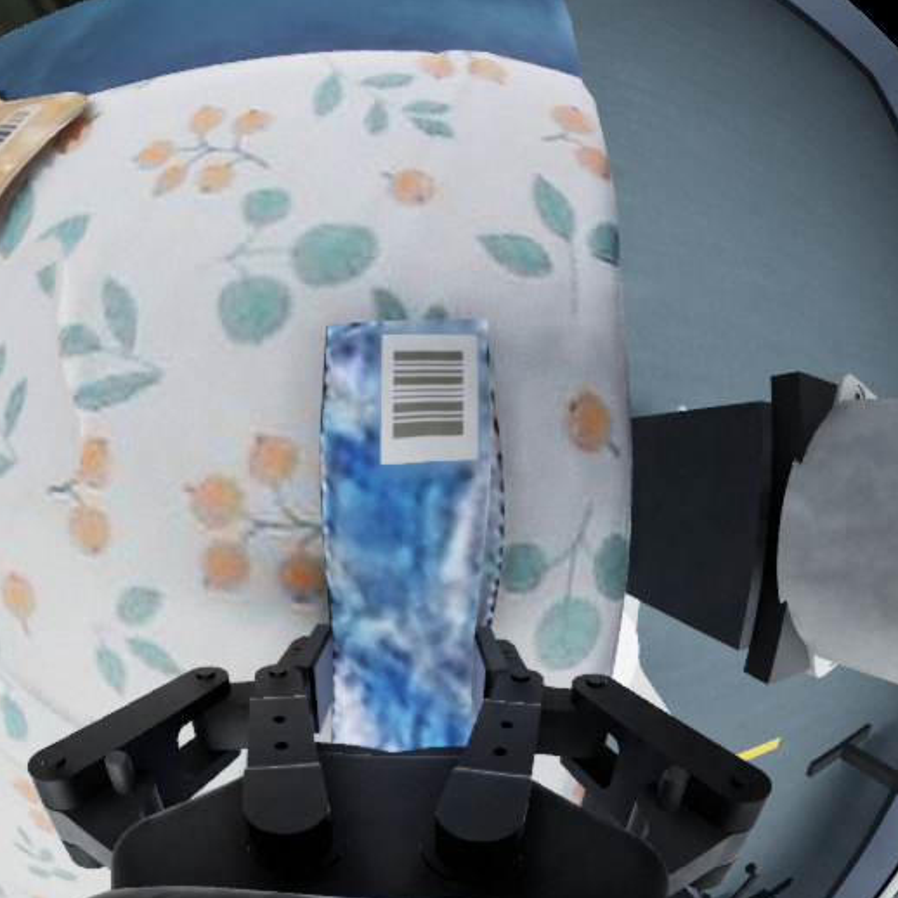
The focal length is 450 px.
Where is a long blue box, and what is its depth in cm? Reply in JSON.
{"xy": [418, 463], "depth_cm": 13.2}
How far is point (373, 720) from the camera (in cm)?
13.7
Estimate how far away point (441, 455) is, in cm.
13.1
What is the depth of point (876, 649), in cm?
13.0
